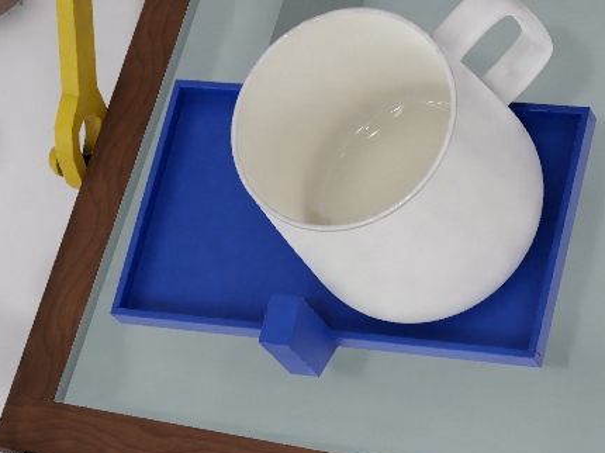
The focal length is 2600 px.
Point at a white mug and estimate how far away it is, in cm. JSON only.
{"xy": [339, 104], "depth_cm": 96.3}
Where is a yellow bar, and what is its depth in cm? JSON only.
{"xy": [80, 37], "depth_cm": 101.3}
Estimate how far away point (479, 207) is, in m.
0.902
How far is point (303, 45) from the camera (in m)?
0.915
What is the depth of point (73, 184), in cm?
103.4
